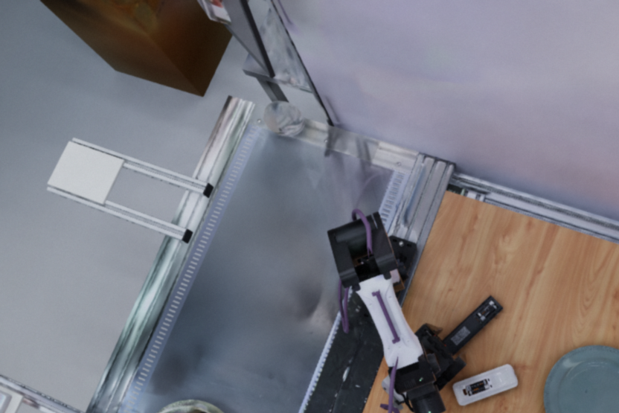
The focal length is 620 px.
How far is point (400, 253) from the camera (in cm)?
137.8
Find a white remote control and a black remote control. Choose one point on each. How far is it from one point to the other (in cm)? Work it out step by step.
White remote control: pixel (493, 377), depth ≈ 129.9 cm
Black remote control: pixel (476, 324), depth ≈ 133.9 cm
Difference in the image plane ≈ 11.0 cm
Depth difference = 133.9 - 129.9 = 4.0 cm
Distance = sqrt(difference in the image plane^2 + depth difference^2) = sqrt(11.0^2 + 4.0^2) = 11.7 cm
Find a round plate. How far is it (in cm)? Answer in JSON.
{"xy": [589, 399], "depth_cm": 127.5}
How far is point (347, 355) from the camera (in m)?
1.372
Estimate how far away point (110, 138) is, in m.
2.510
